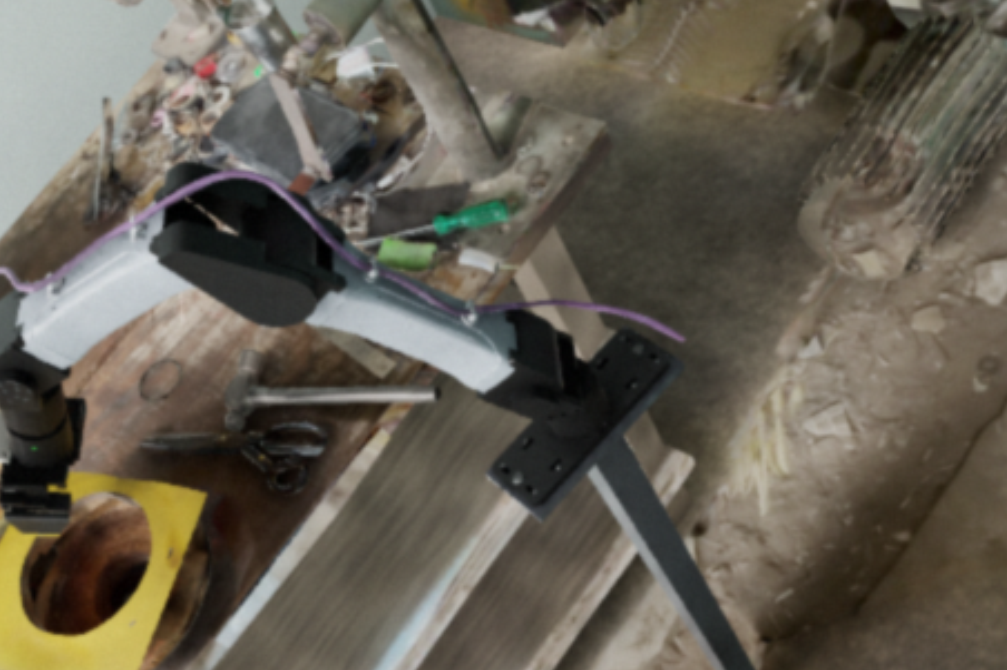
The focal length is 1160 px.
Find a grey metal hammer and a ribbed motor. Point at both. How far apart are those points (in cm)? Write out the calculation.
Grey metal hammer: pixel (246, 399), depth ~ 132.4 cm
Ribbed motor: pixel (885, 179), depth ~ 206.2 cm
Offset across the image ~ 108.4 cm
Depth offset = 206.2 - 132.4 = 73.8 cm
Total distance = sqrt(offset across the image**2 + depth offset**2) = sqrt(108.4**2 + 73.8**2) = 131.1 cm
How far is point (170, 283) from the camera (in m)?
0.896
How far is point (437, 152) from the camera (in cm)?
143.5
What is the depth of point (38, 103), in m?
2.406
